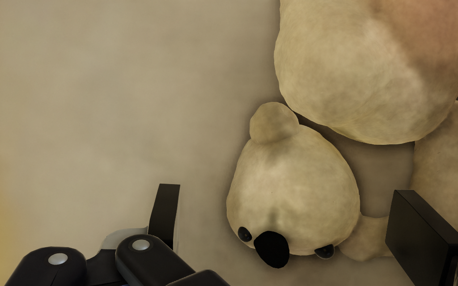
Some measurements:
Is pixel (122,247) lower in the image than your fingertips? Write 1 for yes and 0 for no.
1
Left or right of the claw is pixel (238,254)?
left
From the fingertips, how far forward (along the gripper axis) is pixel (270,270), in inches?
0.6 inches
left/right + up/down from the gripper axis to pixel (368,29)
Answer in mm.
29 millimeters right; 61 millimeters up
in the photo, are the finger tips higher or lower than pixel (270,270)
higher
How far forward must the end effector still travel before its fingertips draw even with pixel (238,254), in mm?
21 millimeters
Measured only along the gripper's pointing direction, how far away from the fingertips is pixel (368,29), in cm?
0.6 centimeters
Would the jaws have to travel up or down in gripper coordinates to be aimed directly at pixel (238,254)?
down
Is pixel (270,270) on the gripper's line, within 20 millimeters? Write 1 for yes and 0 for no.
0
